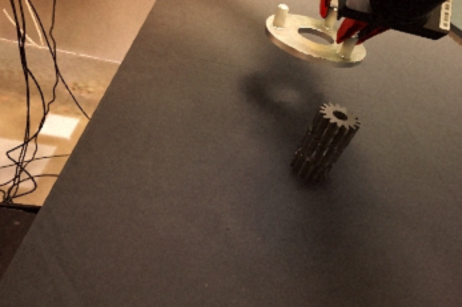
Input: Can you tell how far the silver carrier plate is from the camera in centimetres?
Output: Around 35.9 cm.
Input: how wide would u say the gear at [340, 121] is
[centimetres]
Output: Somewhere near 4.1 cm.
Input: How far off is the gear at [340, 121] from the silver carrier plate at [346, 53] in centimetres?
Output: Roughly 12.4 cm in a straight line.
